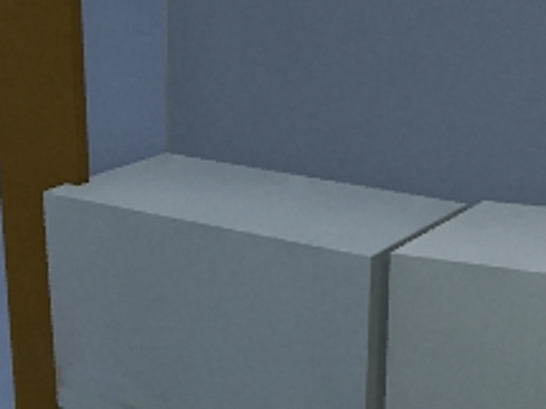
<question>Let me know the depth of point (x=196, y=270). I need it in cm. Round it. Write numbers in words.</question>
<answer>Eighty-eight centimetres</answer>
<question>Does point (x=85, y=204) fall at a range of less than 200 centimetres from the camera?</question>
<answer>Yes</answer>
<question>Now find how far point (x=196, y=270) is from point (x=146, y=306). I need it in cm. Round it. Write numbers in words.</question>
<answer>Six centimetres</answer>
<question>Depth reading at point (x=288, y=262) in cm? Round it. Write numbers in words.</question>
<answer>Eighty-three centimetres</answer>
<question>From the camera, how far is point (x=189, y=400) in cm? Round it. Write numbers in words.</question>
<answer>Ninety-two centimetres</answer>
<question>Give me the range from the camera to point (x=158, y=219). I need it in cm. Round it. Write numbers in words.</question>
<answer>Eighty-nine centimetres</answer>
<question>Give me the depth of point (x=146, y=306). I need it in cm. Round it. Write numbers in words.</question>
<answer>Ninety-two centimetres</answer>
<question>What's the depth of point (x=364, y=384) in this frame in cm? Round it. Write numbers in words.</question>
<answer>Eighty-two centimetres</answer>
